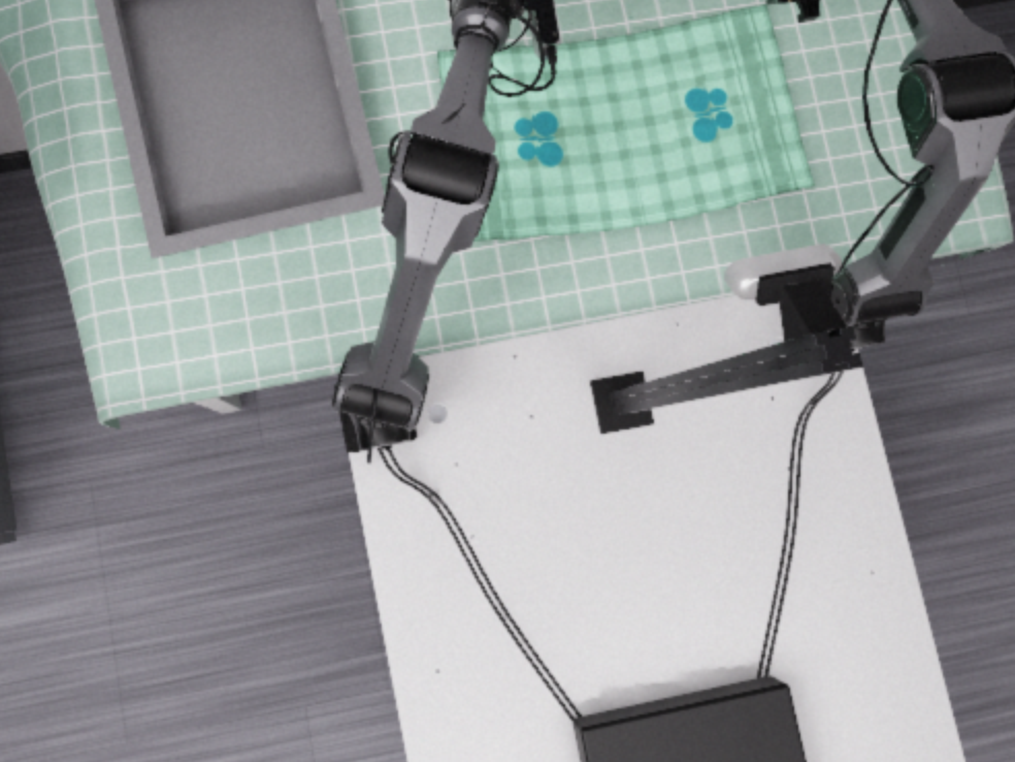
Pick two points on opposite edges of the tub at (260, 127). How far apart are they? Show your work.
Real size: about 29.3 cm
Edges: (120, 114), (350, 63)
Size in pixels = sqrt((350 - 120)^2 + (114 - 63)^2) = 236 px
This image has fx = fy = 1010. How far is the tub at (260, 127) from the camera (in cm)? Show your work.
Distance = focal length * real size / size in pixels = 1010 * 29.3 / 236 = 125.4 cm
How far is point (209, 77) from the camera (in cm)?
131.5
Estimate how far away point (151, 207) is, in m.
1.231
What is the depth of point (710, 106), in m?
1.355
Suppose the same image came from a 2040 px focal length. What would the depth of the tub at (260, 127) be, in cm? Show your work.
Distance = focal length * real size / size in pixels = 2040 * 29.3 / 236 = 253.3 cm
